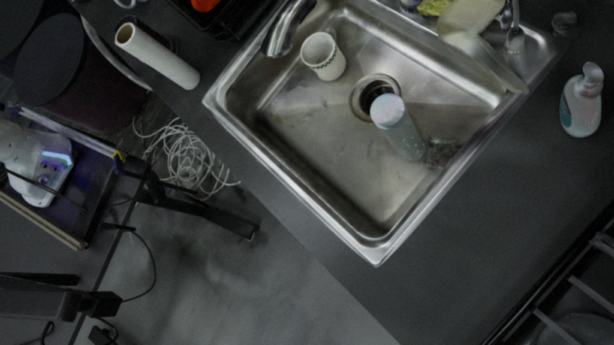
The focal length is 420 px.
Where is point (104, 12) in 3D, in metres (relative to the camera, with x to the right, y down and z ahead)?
(-0.580, -0.458, 1.217)

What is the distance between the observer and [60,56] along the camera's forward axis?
2034 millimetres

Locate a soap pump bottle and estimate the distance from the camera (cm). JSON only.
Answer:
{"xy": [584, 94], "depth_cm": 53.3}

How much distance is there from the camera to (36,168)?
3.831ft

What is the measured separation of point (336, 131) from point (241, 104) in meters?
0.241

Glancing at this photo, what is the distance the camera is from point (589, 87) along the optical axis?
0.527m

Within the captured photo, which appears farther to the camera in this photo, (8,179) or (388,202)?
(8,179)

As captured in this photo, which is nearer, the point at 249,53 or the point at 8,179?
the point at 249,53

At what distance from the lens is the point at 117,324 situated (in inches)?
79.93

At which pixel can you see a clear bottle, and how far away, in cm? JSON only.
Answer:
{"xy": [407, 138], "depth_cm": 73.8}

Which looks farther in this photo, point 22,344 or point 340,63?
point 22,344

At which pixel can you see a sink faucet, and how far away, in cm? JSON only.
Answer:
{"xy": [284, 32], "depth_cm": 67.9}

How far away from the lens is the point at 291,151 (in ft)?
3.223

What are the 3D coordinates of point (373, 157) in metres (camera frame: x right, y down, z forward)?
(0.142, -0.033, 0.904)

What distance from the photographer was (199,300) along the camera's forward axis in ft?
6.137

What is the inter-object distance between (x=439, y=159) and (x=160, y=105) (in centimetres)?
180.2

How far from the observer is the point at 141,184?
1172 mm

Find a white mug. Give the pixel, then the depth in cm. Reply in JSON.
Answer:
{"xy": [325, 63], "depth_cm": 91.2}

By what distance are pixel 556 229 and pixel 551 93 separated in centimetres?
21.4

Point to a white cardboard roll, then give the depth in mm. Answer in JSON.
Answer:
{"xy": [147, 50], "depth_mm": 852}

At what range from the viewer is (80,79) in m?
2.002

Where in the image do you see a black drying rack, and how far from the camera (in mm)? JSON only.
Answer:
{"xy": [229, 4], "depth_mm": 844}

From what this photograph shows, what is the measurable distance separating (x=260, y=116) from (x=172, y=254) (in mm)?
1202
